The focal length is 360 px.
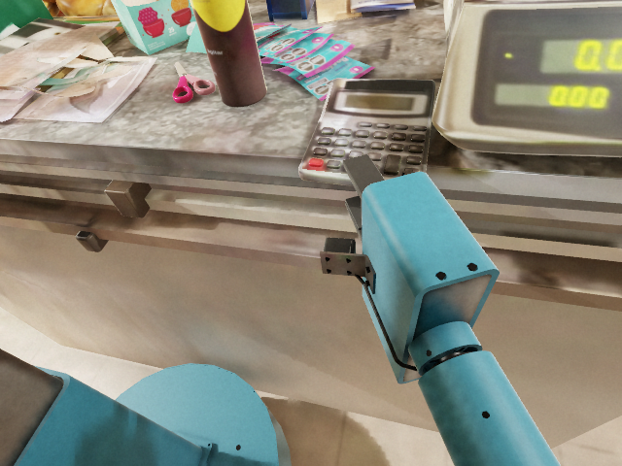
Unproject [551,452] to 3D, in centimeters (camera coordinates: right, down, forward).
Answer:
(11.7, 10.8, 17.8)

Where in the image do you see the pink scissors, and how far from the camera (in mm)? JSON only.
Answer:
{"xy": [183, 77], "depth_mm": 518}

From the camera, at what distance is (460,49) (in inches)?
12.41

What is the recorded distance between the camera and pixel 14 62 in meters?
0.583

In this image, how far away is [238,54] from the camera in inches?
16.30

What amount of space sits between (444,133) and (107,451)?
2.267 feet

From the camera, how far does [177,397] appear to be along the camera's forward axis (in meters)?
1.033

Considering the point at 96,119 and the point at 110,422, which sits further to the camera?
the point at 110,422

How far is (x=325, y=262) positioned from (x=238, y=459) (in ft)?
2.820

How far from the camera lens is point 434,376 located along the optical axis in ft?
0.676

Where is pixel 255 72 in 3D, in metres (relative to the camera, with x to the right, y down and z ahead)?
(-0.068, -0.194, 0.440)

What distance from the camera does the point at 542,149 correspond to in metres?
0.312

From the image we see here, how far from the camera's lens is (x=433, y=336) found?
8.58 inches

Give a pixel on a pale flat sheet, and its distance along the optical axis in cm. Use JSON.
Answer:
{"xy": [52, 107], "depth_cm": 51.4}

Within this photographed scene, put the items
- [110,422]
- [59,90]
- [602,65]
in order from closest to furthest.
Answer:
[602,65], [59,90], [110,422]

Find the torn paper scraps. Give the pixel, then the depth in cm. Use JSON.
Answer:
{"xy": [26, 46], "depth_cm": 62.3}

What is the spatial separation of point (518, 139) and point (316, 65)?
0.280 meters

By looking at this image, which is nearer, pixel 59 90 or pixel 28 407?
pixel 28 407

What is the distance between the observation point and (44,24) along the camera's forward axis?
667mm

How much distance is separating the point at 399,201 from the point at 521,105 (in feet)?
0.545
